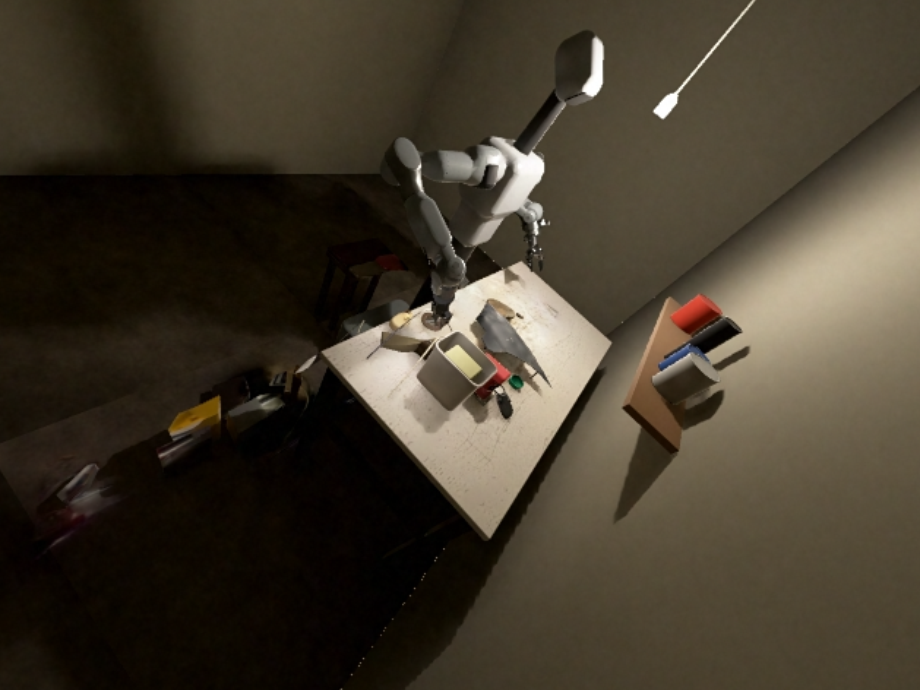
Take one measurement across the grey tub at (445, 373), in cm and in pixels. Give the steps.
Physical span ~ 22.9 cm
Opposite edges: (430, 393), (477, 346)
Apparent span = sqrt((477 - 430)**2 + (393 - 346)**2) = 66 px
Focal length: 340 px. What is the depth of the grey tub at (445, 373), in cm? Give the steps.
Depth = focal length * physical span / apparent span = 340 * 22.9 / 66 = 118.0 cm
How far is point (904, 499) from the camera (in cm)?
40.0
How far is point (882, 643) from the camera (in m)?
0.32
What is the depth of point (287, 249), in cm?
251.8
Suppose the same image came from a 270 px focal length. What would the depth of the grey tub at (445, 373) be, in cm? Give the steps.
Depth = focal length * physical span / apparent span = 270 * 22.9 / 66 = 93.7 cm
